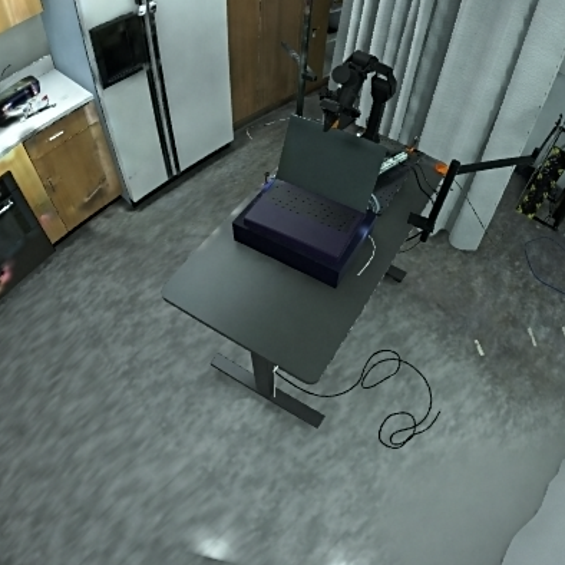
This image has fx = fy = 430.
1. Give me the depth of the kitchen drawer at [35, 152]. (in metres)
2.00 m.
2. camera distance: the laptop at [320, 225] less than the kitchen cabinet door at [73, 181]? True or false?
True.
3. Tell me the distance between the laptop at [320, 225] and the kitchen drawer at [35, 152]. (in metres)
1.69 m.
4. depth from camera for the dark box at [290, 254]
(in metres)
1.38 m.
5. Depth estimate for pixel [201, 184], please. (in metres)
2.87 m.
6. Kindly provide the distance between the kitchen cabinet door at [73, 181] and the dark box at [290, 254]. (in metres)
1.68 m.
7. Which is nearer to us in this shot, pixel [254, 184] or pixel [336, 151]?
Pixel [336, 151].
